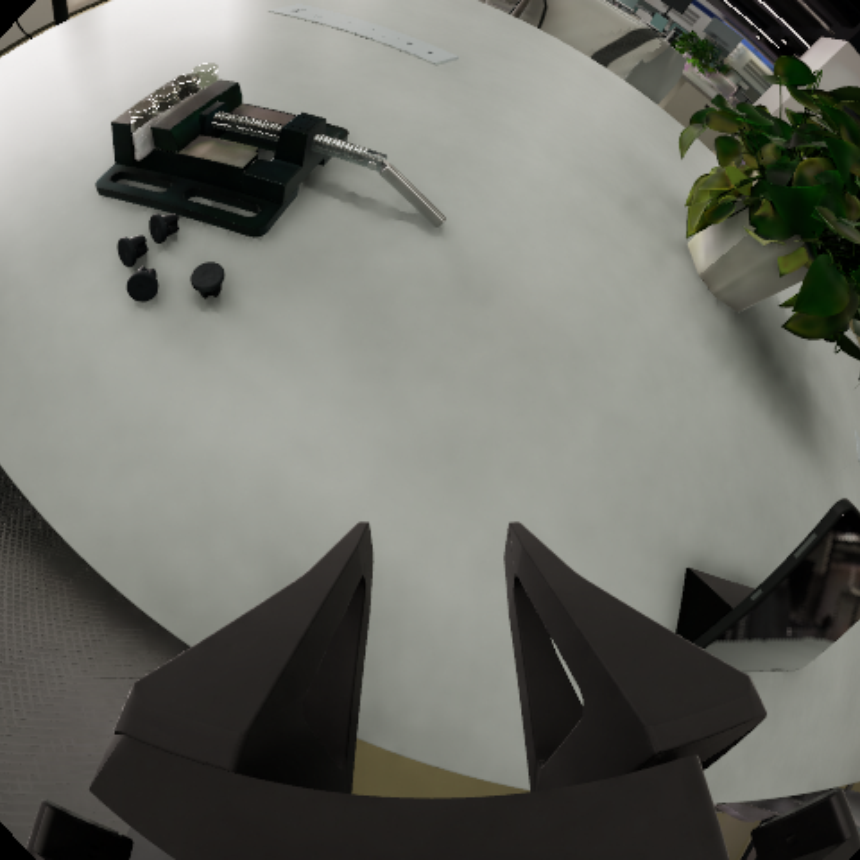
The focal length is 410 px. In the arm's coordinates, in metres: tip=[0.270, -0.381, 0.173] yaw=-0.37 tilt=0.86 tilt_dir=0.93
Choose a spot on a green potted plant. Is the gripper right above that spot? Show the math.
Green potted plant: at (733, 217)
Going straight down, the gripper lands at: (384, 548)
Gap right in the picture ≈ 0.324 m
Gap up in the picture ≈ 0.303 m
Picture right, in the arm's axes = (cos(yaw), sin(yaw)) = (cos(-0.37), sin(-0.37)) = (0.932, -0.362)
Picture up, in the arm's axes = (-sin(yaw), cos(yaw)) = (0.362, 0.932)
Move = gap right × picture right + gap up × picture up = 0.324 × (0.932, -0.362) + 0.303 × (0.362, 0.932) = (0.412, 0.165) m
New position = tip + move = (0.270, -0.381) + (0.412, 0.165) = (0.682, -0.216) m
Length of the move = √(0.412² + 0.165²) = 0.444 m
Lined up (within 0.02 m)? 0.444 ≥ 0.02, so no
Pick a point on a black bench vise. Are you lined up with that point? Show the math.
Black bench vise: at (217, 171)
Going straight down, the gripper lands at: (384, 548)
Gap right in the picture ≈ -0.127 m
Gap up in the picture ≈ 0.208 m
Picture right, in the arm's axes = (cos(yaw), sin(yaw)) = (cos(-0.37), sin(-0.37)) = (0.932, -0.362)
Picture up, in the arm's axes = (-sin(yaw), cos(yaw)) = (0.362, 0.932)
Move = gap right × picture right + gap up × picture up = -0.127 × (0.932, -0.362) + 0.208 × (0.362, 0.932) = (-0.043, 0.240) m
New position = tip + move = (0.270, -0.381) + (-0.043, 0.240) = (0.227, -0.141) m
Length of the move = √((-0.043)² + 0.240²) = 0.244 m
Lined up (within 0.02 m)? 0.244 ≥ 0.02, so no
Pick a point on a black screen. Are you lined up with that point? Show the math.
Black screen: at (776, 627)
Going straight down, the gripper lands at: (384, 548)
Gap right in the picture ≈ 0.252 m
Gap up in the picture ≈ -0.075 m
Picture right, in the arm's axes = (cos(yaw), sin(yaw)) = (cos(-0.37), sin(-0.37)) = (0.932, -0.362)
Picture up, in the arm's axes = (-sin(yaw), cos(yaw)) = (0.362, 0.932)
Move = gap right × picture right + gap up × picture up = 0.252 × (0.932, -0.362) + (-0.075) × (0.362, 0.932) = (0.208, -0.161) m
New position = tip + move = (0.270, -0.381) + (0.208, -0.161) = (0.478, -0.542) m
Length of the move = √(0.208² + (-0.161)²) = 0.263 m
Lined up (within 0.02 m)? 0.263 ≥ 0.02, so no
